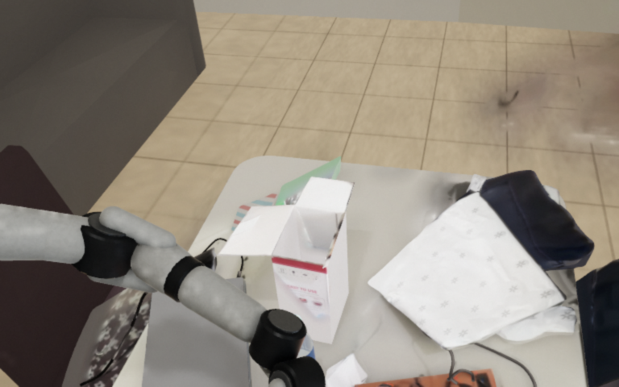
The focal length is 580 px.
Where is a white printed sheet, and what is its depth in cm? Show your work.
Location: (472, 254)
Edge pixels: (420, 233), (514, 344)
Size in the image = sqrt((514 - 420)^2 + (344 - 233)^2) = 145 px
Actual size: about 32.7 cm
Depth = focal length * actual size / size in the image = 580 * 32.7 / 145 = 130.8 cm
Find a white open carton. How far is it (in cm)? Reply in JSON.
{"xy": [302, 230], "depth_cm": 121.5}
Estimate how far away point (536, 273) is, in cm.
126.1
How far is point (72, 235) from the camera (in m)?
0.78
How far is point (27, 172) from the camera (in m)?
1.55
